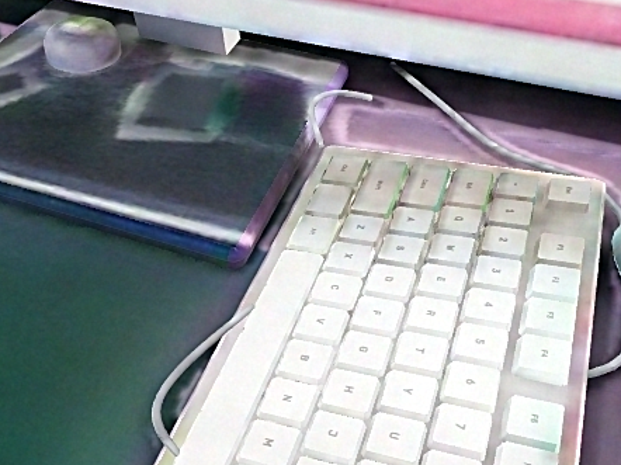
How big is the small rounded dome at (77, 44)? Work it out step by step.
Physical size ≈ 4.1 cm
Edges: (43, 44), (120, 44)
Size in the image = 120 − 43 = 77 px
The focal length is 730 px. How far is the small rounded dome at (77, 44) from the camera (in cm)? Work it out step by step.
Distance = focal length × physical size ÷ size in the image = 730 × 4.1 ÷ 77 = 38.9 cm
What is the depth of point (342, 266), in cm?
29.3
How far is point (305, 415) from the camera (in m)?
0.24
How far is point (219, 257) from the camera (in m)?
0.31
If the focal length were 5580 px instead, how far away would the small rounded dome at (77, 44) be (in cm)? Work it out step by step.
Distance = focal length × physical size ÷ size in the image = 5580 × 4.1 ÷ 77 = 297.1 cm
